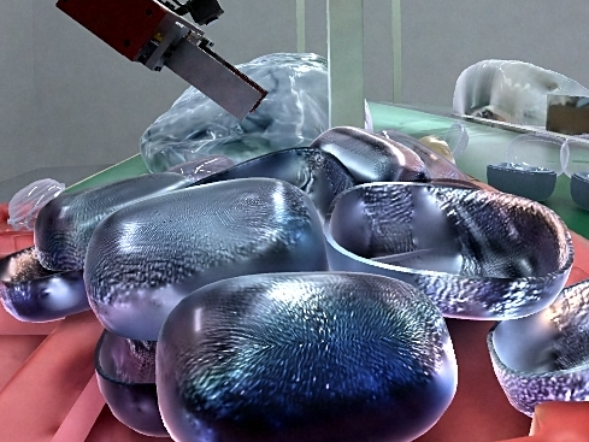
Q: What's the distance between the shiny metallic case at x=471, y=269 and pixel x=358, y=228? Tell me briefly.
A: The distance is about 0.034 m.
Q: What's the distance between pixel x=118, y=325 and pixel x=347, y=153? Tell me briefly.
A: The distance is about 0.133 m.
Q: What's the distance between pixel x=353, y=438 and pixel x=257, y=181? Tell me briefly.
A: The distance is about 0.069 m.
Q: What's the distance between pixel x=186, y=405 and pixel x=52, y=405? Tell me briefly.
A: The distance is about 0.045 m.
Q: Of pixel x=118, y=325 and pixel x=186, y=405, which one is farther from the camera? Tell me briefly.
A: I'd go with pixel x=118, y=325.
